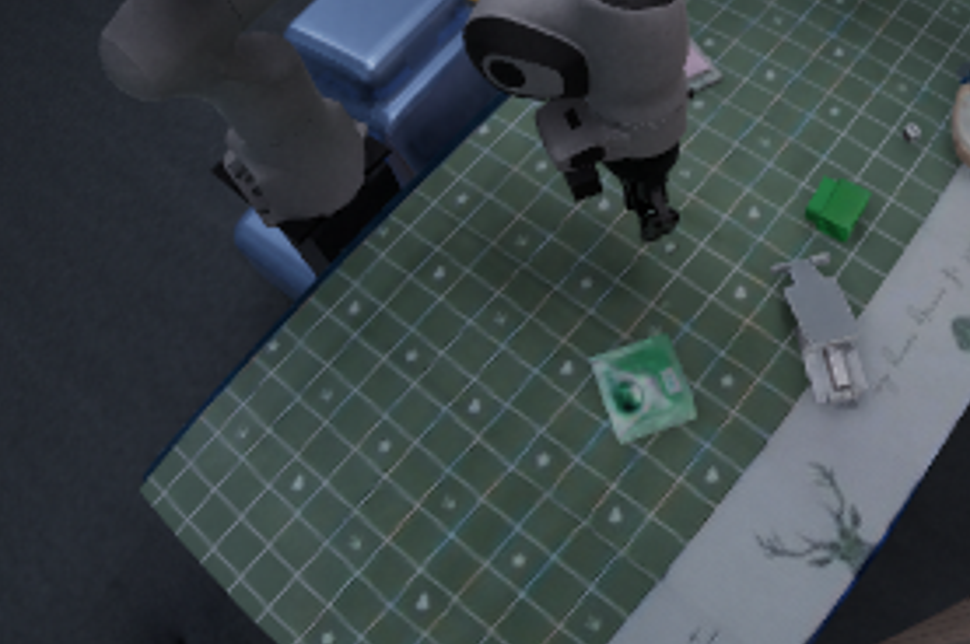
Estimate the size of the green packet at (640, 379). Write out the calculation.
True size: about 9.6 cm
Opposite edges: (630, 347), (658, 430)
Size in pixels = sqrt((658 - 630)^2 + (430 - 347)^2) = 88 px
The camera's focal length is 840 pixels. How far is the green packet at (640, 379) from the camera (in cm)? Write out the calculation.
Distance from the camera = focal length * true size / size in pixels = 840 * 9.6 / 88 = 91.6 cm
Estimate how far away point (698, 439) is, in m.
0.859
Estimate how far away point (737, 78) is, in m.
1.043
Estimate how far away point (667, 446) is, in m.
0.860
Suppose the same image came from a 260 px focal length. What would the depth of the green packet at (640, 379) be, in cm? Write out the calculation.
Distance from the camera = focal length * true size / size in pixels = 260 * 9.6 / 88 = 28.4 cm
